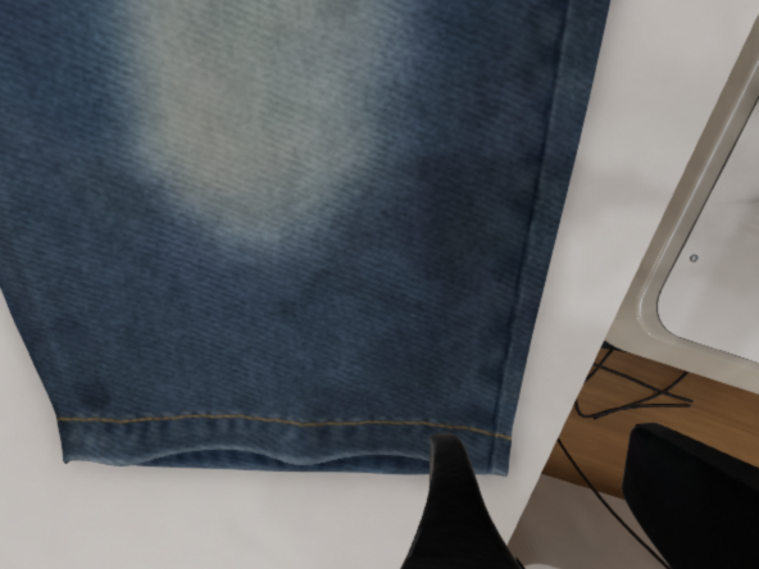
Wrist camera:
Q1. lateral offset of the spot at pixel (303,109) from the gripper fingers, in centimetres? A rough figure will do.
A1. My estimate is 6 cm left.

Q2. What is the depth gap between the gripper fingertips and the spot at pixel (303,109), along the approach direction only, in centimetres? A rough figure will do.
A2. Approx. 7 cm.

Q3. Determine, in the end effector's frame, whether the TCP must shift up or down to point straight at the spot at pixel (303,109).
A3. Move the gripper up.

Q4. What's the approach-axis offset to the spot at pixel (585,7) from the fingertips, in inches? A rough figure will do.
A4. 3 in in the pointing direction.

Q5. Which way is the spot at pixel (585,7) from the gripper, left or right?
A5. My answer: right.

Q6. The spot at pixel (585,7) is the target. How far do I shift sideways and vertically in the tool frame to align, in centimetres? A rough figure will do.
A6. It's 3 cm right and 12 cm up.

